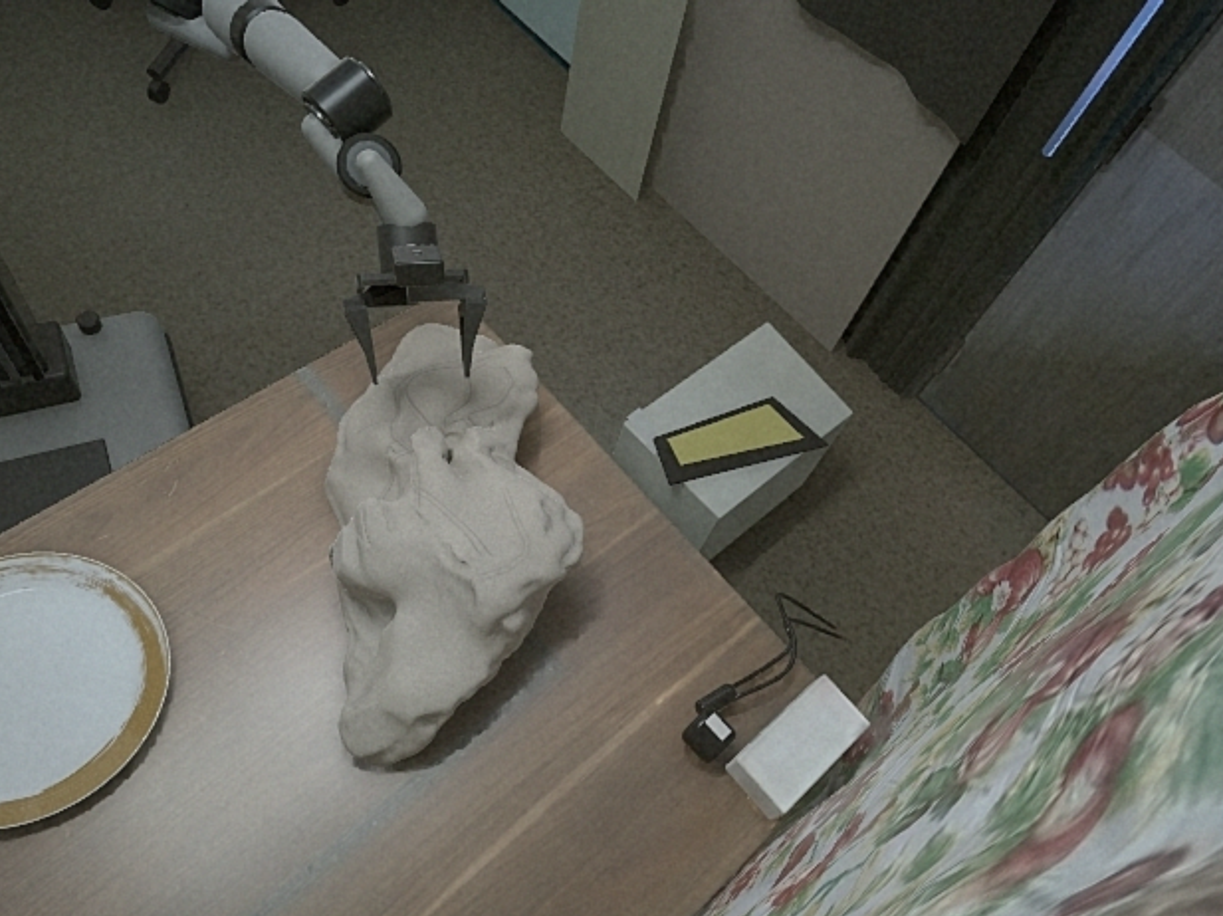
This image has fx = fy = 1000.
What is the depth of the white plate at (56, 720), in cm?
95.9
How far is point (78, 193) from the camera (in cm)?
227.2
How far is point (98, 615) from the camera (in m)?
0.984
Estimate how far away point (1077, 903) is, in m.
0.290
